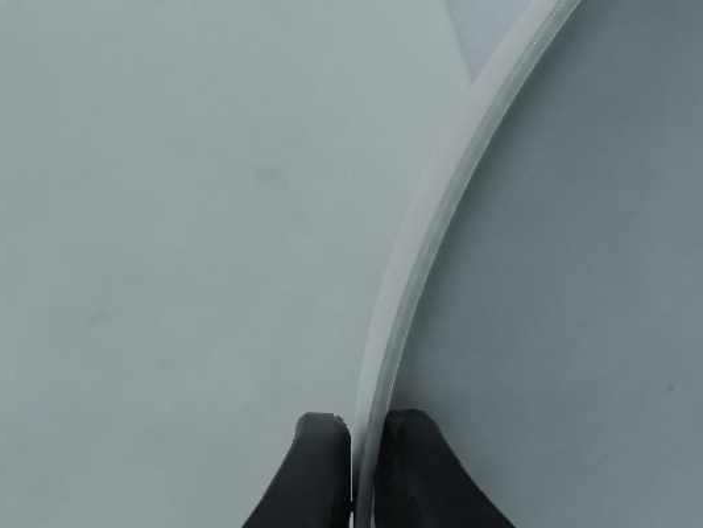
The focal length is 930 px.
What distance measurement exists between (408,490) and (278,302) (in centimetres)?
16.8

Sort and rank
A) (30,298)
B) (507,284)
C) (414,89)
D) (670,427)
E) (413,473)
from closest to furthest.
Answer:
1. (413,473)
2. (507,284)
3. (670,427)
4. (30,298)
5. (414,89)

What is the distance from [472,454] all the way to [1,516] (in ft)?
0.329

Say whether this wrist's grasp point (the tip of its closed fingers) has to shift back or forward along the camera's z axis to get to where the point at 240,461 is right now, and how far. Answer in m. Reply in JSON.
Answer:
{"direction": "forward", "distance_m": 0.114}

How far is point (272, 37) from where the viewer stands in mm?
297

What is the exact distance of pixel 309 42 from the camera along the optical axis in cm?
31.1

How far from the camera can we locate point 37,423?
0.634 feet

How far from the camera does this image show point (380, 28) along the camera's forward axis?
34.9 cm

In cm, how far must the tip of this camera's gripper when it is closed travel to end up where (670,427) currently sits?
5.8

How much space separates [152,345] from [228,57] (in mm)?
98

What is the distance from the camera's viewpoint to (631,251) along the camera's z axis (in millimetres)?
133

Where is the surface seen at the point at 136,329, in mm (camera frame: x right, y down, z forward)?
(-51, 15, 220)

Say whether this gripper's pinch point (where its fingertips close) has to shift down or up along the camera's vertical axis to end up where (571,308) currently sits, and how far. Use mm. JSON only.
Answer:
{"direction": "up", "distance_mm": 23}

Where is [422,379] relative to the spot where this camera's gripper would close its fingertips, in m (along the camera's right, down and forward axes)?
(0.008, -0.013, 0.007)

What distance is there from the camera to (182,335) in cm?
23.0

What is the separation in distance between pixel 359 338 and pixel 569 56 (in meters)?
0.173

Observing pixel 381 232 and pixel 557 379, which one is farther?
pixel 381 232

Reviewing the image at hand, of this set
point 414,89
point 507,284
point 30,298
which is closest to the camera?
point 507,284

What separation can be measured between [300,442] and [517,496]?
5.0 cm

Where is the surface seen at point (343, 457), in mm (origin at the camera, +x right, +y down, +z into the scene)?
(-1, 21, 102)

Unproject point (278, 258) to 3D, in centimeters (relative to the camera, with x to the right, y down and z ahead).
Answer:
(-2.1, -0.2, 26.6)

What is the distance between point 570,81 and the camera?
119mm

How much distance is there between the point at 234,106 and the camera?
0.272m

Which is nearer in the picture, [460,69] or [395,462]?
[395,462]

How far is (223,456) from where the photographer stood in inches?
8.96

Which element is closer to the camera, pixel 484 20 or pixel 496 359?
pixel 496 359

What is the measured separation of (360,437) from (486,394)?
2.8 cm
